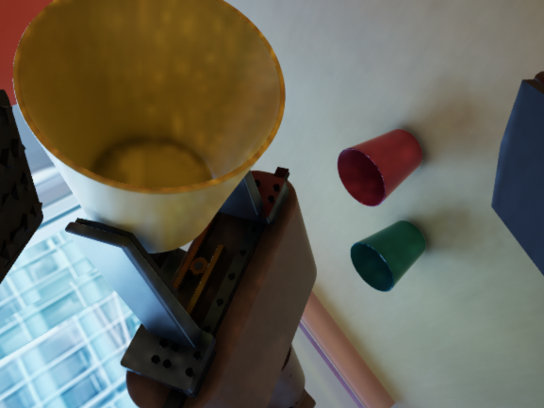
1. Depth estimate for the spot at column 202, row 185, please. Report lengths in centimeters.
That's 13.5 centimeters.
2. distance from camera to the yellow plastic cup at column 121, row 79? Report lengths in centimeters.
It's 19.0 centimeters away.
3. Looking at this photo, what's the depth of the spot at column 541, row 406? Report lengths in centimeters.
Approximately 65.1 centimeters.
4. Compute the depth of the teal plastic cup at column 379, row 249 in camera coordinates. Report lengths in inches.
Around 24.9 inches.
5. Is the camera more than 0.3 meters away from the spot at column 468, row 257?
Yes
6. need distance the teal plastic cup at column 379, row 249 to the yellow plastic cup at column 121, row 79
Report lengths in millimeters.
Roughly 493 millimeters.
